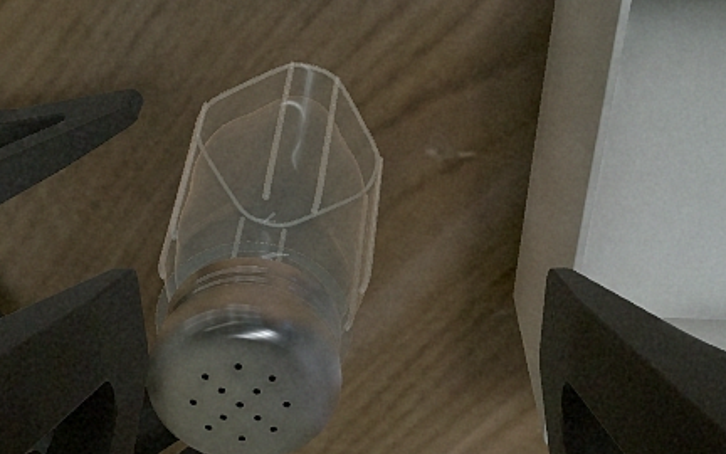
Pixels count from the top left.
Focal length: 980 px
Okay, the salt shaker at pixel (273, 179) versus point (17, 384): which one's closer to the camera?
Point (17, 384)
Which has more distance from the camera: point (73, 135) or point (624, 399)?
Point (73, 135)
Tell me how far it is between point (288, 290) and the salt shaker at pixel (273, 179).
3.0 cm
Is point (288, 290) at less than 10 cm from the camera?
No
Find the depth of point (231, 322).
16.4 cm
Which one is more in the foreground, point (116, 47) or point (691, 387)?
Point (691, 387)
